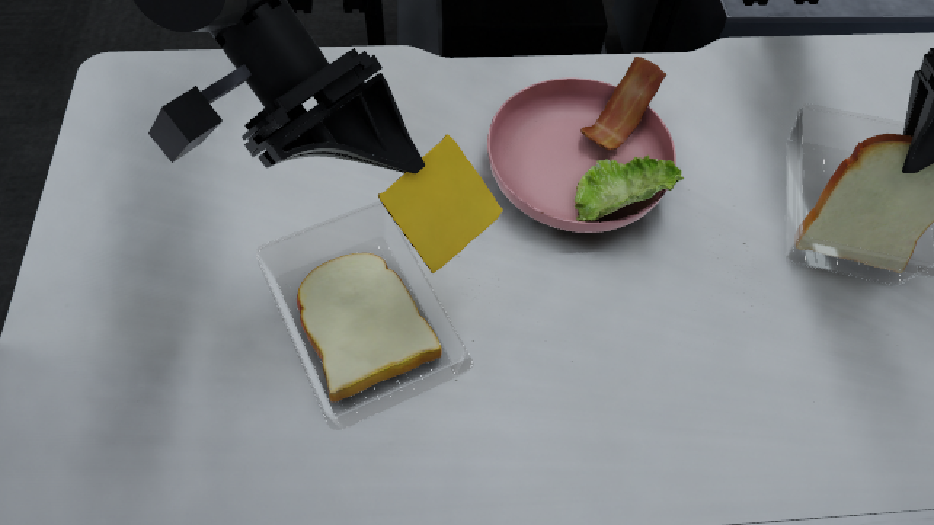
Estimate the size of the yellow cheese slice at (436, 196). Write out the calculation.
Real size: about 7.4 cm
Edges: (418, 171), (468, 242)
Apparent size = sqrt((468 - 418)^2 + (242 - 171)^2) = 87 px
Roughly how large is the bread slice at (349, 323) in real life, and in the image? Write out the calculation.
Real size: about 10.3 cm
Edges: (310, 341), (411, 297)
Apparent size = sqrt((411 - 310)^2 + (341 - 297)^2) = 110 px
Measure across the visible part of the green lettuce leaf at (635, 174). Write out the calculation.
Real size: about 10.7 cm
Edges: (574, 199), (670, 160)
Apparent size = sqrt((670 - 574)^2 + (199 - 160)^2) = 104 px
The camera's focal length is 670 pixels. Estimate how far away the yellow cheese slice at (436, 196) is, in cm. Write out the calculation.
Distance = focal length * real size / apparent size = 670 * 7.4 / 87 = 57.0 cm
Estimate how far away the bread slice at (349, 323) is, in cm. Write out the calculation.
Distance = focal length * real size / apparent size = 670 * 10.3 / 110 = 62.7 cm
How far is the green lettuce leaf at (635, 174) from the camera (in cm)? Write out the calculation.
Distance = focal length * real size / apparent size = 670 * 10.7 / 104 = 68.9 cm
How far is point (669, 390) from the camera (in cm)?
62.8
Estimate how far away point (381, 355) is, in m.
0.61
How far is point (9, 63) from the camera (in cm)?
182.8
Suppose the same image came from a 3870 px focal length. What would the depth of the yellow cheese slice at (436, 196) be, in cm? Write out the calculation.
Distance = focal length * real size / apparent size = 3870 * 7.4 / 87 = 329.2 cm
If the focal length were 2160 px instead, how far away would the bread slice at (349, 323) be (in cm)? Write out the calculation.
Distance = focal length * real size / apparent size = 2160 * 10.3 / 110 = 202.3 cm
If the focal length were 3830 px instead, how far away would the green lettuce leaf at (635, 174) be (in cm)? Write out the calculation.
Distance = focal length * real size / apparent size = 3830 * 10.7 / 104 = 394.0 cm
